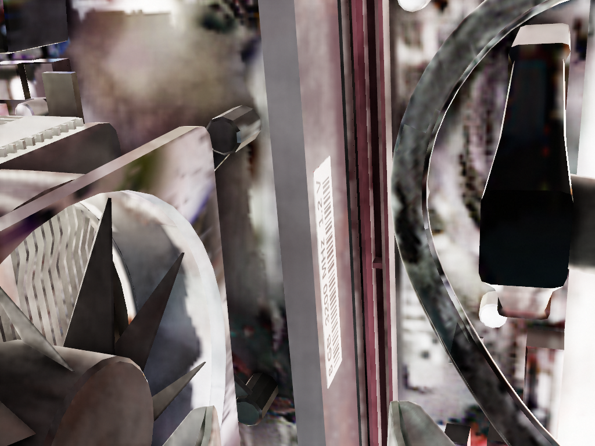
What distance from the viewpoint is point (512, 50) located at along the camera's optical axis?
112mm

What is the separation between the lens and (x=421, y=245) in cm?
12.7

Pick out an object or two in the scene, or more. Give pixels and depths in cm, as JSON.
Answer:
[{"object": "installed ram stick", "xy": [318, 245], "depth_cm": 13.1}]

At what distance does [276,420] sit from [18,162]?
0.11 metres

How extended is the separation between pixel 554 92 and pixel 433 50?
0.132 ft

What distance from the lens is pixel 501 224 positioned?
10.2cm

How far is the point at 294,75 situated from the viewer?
11.6cm

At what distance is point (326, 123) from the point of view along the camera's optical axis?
13.3 cm

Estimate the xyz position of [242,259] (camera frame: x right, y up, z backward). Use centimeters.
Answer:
(-1.4, -1.0, -17.7)

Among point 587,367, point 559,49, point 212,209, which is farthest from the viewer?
point 587,367

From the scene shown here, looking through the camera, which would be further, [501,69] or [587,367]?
[587,367]

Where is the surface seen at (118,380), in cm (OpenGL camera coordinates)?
(-3.0, -2.6, -11.3)

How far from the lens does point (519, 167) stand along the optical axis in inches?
3.99

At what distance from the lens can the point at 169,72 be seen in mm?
163

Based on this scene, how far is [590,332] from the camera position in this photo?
0.17 meters

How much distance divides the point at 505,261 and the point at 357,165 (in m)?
0.06

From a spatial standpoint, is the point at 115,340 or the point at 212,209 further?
the point at 115,340
